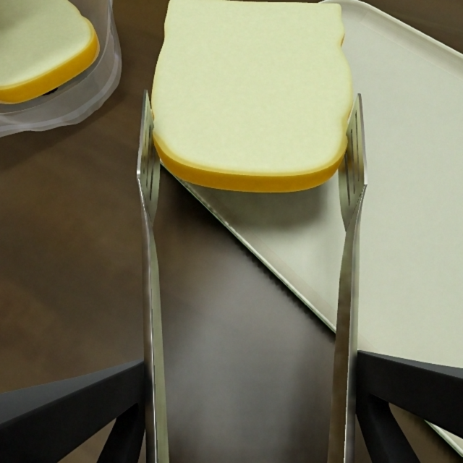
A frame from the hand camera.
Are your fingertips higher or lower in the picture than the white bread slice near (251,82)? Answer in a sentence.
In the picture, the fingertips appear lower than the white bread slice near (251,82).
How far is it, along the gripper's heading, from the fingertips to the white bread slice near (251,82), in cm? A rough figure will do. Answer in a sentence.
Along where the gripper points, the separation between its tips and the white bread slice near (251,82) is 10 cm.
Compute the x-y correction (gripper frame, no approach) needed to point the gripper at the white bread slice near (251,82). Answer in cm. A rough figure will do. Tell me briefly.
You'd move 1 cm to the right and 11 cm up.
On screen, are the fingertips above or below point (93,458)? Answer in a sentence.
In the frame, the fingertips are above point (93,458).
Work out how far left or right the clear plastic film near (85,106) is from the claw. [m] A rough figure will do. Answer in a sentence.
The off-center distance of the clear plastic film near (85,106) from the gripper centerline is 0.11 m to the left.
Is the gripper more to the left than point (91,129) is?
No.
